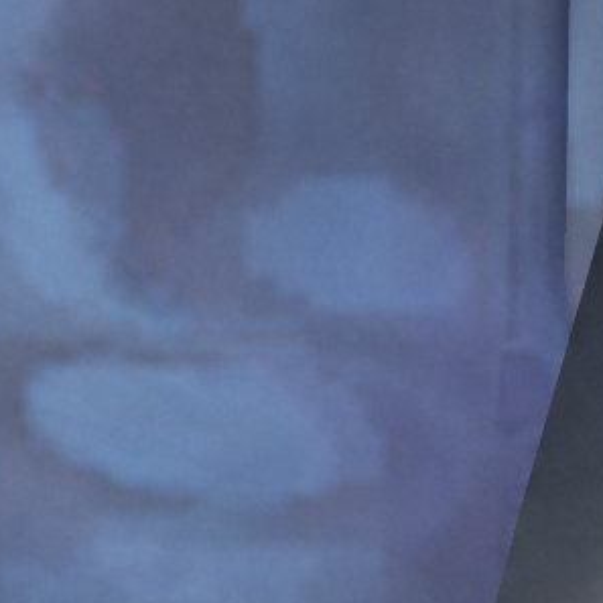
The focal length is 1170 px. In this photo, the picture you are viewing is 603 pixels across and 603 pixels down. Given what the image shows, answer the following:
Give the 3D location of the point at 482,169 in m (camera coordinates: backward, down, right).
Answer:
(-0.196, -0.022, 0.030)

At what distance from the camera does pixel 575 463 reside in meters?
0.028

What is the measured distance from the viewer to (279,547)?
236mm

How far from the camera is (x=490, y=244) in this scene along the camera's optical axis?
20.0cm

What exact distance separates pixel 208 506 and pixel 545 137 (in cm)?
10.0

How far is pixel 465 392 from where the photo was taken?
0.212 metres

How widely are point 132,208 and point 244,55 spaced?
0.033 metres

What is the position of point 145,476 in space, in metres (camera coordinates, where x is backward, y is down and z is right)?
(-0.233, 0.034, -0.030)

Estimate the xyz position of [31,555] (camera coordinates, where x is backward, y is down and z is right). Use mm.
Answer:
(-243, 51, -54)

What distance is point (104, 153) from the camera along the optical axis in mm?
204

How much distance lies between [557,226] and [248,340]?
0.195ft

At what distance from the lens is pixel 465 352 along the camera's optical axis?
20.9 cm

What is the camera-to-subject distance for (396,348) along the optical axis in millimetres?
211

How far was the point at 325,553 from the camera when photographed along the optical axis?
0.235m

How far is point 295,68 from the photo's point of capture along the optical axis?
19.5 cm

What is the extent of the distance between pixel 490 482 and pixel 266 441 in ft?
0.142

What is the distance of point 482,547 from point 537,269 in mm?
60
